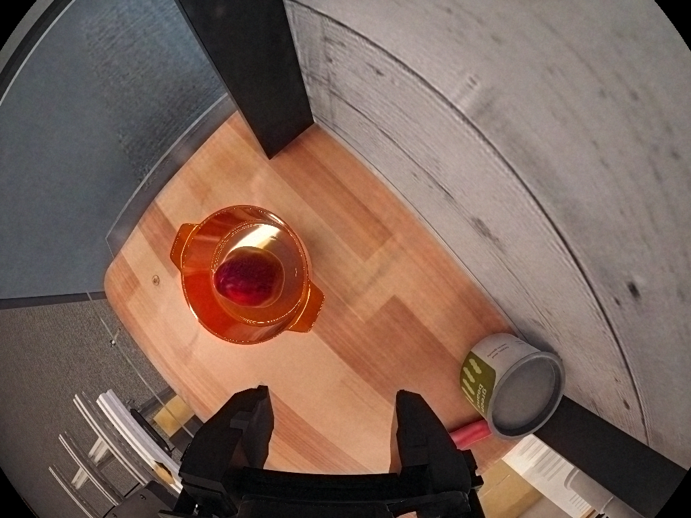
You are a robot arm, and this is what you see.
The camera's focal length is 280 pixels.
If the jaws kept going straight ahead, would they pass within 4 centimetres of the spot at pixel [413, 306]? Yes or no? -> no
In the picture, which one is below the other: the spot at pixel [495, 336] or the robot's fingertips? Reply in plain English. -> The robot's fingertips appear below the spot at pixel [495, 336] in the picture.
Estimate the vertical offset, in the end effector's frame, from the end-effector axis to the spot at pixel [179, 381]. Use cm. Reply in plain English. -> In the gripper's frame, the vertical correction needed to align with the spot at pixel [179, 381] is 6.2 centimetres down.
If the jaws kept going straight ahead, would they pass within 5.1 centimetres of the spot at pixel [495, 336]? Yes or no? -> no
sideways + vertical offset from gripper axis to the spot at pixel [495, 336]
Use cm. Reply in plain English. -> It's 12.0 centimetres to the right and 1.6 centimetres down in the gripper's frame.
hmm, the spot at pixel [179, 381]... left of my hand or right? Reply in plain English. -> Pretty sure it's left.
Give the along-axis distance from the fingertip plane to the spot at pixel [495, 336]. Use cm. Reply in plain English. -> The spot at pixel [495, 336]: 7.8 centimetres.
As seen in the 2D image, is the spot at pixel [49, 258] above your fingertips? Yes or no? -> Yes.
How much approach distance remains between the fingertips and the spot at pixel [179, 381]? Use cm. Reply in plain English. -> Roughly 7.4 centimetres.
